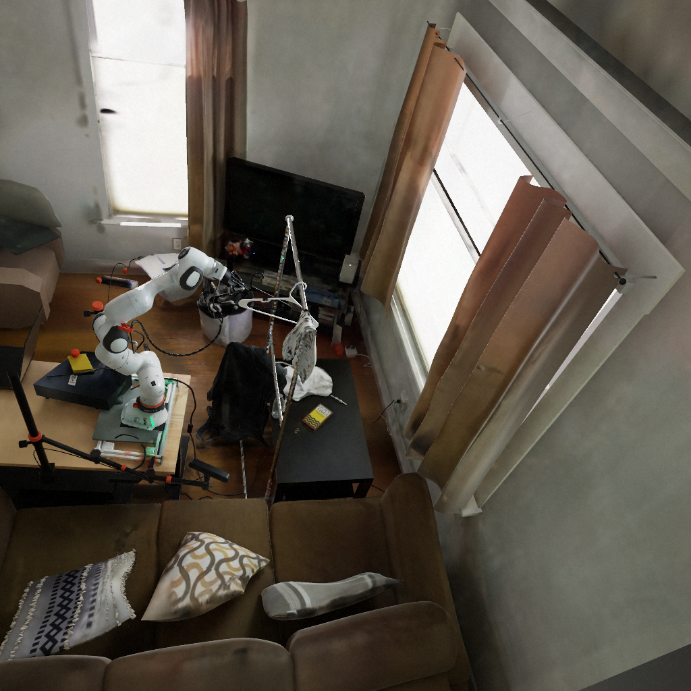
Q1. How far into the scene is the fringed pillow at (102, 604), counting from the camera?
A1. 7.4 feet.

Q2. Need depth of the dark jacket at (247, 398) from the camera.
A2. 11.7 feet.

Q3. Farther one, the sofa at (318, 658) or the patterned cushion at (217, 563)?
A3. The patterned cushion.

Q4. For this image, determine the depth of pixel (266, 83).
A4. 11.8 feet.

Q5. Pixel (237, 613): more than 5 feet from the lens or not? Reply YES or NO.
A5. YES.

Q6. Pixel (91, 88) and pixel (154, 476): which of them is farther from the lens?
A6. Pixel (91, 88).

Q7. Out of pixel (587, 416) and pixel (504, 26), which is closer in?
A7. Pixel (587, 416).

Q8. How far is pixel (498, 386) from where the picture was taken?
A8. 7.7 feet.

